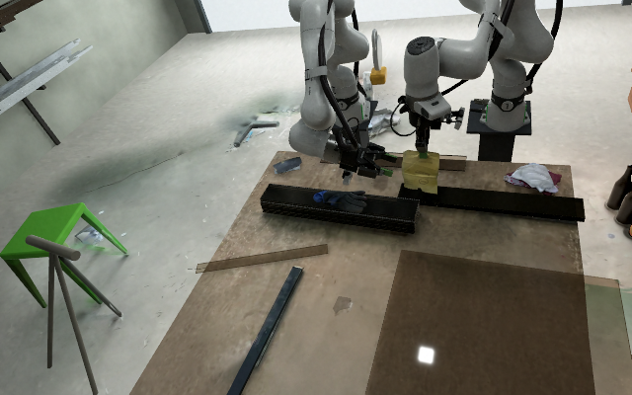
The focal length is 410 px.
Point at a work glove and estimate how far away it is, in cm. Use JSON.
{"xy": [341, 199], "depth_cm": 145.7}
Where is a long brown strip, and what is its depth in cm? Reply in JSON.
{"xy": [274, 255], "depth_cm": 143.5}
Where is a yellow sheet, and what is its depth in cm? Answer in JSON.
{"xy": [421, 169], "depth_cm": 128.4}
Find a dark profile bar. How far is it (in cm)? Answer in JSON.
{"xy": [258, 350], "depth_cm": 117.9}
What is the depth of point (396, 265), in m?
1.312
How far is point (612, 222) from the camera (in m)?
2.192
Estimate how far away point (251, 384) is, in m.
1.123
